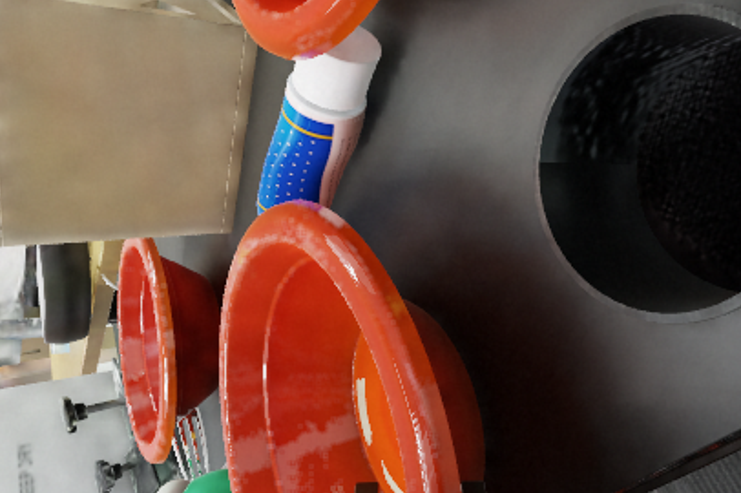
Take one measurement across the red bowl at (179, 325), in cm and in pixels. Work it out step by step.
Actual size ≈ 12.9 cm
Edges: (169, 261), (169, 447)
Apparent size = 447 - 261 = 186 px
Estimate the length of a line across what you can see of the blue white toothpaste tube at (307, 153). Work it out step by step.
Actual size ≈ 3.5 cm
Edges: (270, 143), (346, 165)
Apparent size = sqrt((346 - 270)^2 + (165 - 143)^2) = 79 px
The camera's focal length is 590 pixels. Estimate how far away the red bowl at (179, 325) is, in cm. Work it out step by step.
Distance from the camera = focal length * actual size / apparent size = 590 * 12.9 / 186 = 40.9 cm
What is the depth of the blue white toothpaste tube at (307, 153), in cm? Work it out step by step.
Distance from the camera = focal length * actual size / apparent size = 590 * 3.5 / 79 = 26.1 cm
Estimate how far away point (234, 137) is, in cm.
37.5
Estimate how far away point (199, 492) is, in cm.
34.2
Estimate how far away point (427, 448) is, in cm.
14.3
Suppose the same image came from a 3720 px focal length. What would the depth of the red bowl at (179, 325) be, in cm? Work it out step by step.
Distance from the camera = focal length * actual size / apparent size = 3720 * 12.9 / 186 = 258.0 cm
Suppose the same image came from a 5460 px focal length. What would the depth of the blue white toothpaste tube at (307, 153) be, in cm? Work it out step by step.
Distance from the camera = focal length * actual size / apparent size = 5460 * 3.5 / 79 = 241.9 cm
